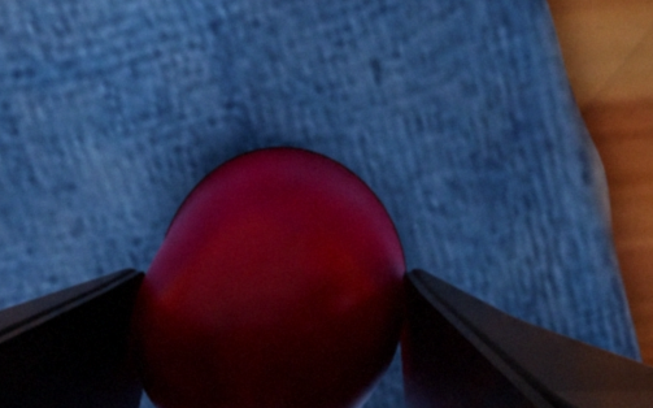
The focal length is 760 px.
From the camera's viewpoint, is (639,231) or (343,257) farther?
(639,231)

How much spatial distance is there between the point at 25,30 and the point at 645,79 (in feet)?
0.332

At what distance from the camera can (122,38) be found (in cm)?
11.8

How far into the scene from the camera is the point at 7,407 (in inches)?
2.54

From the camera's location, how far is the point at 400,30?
11.8cm

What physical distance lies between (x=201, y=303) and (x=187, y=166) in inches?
1.70

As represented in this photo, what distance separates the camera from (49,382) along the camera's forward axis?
7.3cm

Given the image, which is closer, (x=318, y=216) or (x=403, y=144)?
(x=318, y=216)

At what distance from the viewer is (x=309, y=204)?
95mm

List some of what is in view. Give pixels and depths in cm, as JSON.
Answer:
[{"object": "red rounded toy", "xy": [262, 276], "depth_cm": 8.3}]

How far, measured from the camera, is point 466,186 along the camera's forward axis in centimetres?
12.2

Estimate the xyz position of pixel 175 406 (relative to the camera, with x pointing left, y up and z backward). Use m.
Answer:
(0.017, -0.023, -0.085)

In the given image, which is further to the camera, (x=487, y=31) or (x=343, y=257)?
(x=487, y=31)

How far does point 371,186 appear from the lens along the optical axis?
0.122 m

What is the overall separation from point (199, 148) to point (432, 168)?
0.037 metres

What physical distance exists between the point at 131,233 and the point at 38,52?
0.104 feet

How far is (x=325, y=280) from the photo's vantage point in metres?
0.086

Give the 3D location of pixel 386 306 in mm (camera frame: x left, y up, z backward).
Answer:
(-7, -13, -95)
